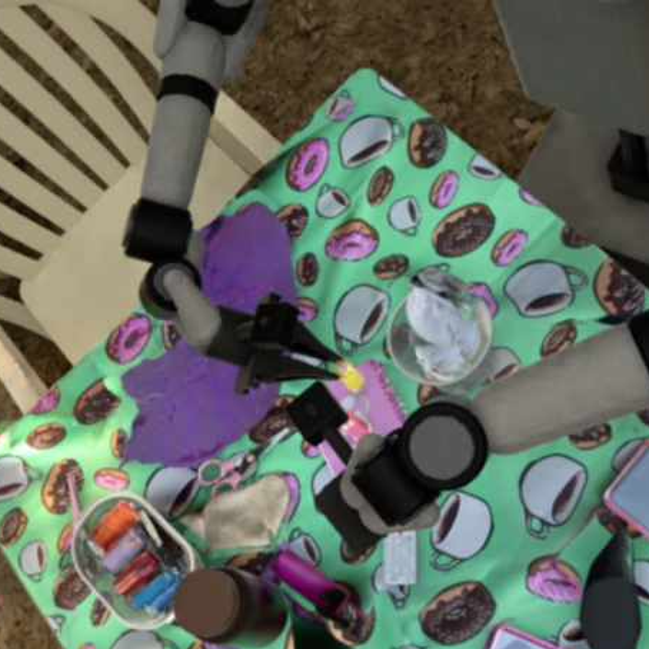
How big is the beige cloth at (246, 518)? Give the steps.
Physical span ≈ 11.2 cm
Endpoints: (200, 538), (288, 502)
Span in the image = √((288 - 200)² + (538 - 502)²) = 95 px
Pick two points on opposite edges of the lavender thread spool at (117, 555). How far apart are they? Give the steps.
Physical span ≈ 6.1 cm
Endpoints: (104, 570), (142, 531)
Span in the image = √((142 - 104)² + (570 - 531)²) = 54 px
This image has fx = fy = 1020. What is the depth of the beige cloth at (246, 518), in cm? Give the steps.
Distance = focal length · physical span / span in the image = 1020 · 11.2 / 95 = 120.3 cm
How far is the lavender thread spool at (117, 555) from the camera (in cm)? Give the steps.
Distance = focal length · physical span / span in the image = 1020 · 6.1 / 54 = 115.2 cm
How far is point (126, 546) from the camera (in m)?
1.15
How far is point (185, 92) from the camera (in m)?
1.07
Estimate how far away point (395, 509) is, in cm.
75.5
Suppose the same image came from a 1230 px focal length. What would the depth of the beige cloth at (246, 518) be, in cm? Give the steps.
Distance = focal length · physical span / span in the image = 1230 · 11.2 / 95 = 145.0 cm
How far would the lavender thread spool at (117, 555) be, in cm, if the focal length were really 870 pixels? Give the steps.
Distance = focal length · physical span / span in the image = 870 · 6.1 / 54 = 98.3 cm
